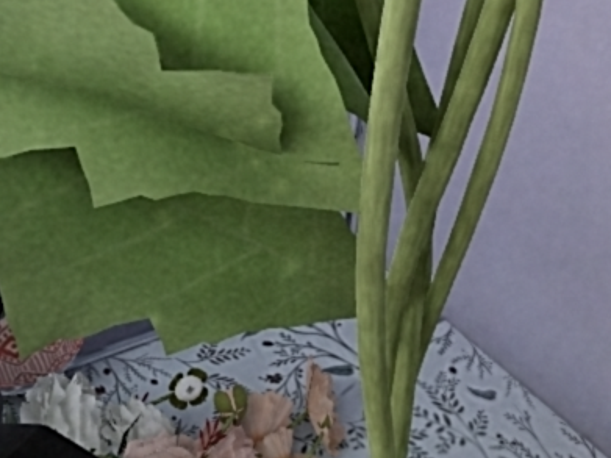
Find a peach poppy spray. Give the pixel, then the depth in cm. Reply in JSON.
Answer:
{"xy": [266, 415], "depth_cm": 70.0}

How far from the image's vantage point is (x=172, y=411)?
29.84 inches

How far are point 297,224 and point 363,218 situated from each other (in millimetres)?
12

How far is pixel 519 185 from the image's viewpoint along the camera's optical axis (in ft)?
2.439

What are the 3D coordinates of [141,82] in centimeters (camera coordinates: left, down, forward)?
(1.7, -1.5, 8.8)

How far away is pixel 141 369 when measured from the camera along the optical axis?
798 millimetres

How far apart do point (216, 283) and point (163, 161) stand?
26 mm

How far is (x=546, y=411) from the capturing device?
30.85 inches

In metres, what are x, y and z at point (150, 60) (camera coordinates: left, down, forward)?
(0.015, -0.017, 0.086)

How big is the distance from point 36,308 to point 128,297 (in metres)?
0.011

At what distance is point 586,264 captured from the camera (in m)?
0.706

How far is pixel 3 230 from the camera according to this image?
0.094 metres

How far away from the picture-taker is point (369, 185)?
10.1cm

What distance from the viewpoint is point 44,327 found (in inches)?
3.94
